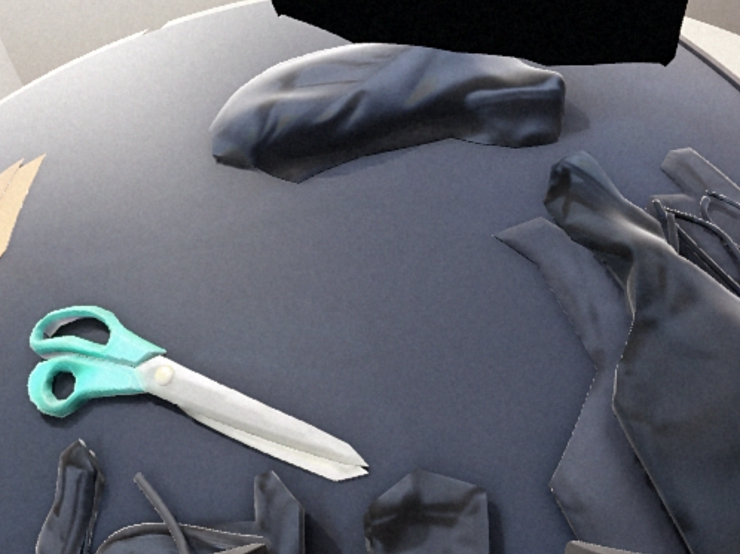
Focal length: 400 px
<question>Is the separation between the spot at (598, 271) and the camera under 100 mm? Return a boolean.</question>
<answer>false</answer>
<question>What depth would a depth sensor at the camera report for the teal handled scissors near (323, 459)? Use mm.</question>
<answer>158 mm</answer>
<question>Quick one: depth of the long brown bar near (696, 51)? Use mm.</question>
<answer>442 mm</answer>
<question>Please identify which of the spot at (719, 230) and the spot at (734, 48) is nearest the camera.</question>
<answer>the spot at (719, 230)</answer>
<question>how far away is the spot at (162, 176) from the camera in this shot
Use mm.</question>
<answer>301 mm</answer>
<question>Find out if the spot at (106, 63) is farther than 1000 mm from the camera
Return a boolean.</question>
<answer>false</answer>
